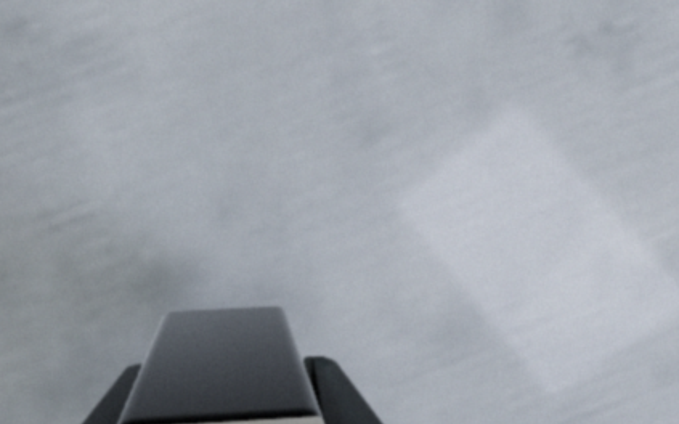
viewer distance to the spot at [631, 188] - 16.9 cm
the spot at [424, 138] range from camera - 16.0 cm
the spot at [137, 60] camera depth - 14.8 cm
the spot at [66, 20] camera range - 14.5 cm
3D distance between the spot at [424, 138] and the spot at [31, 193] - 8.4 cm
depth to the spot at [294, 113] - 15.4 cm
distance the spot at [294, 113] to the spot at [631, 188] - 7.7 cm
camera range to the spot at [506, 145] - 16.3 cm
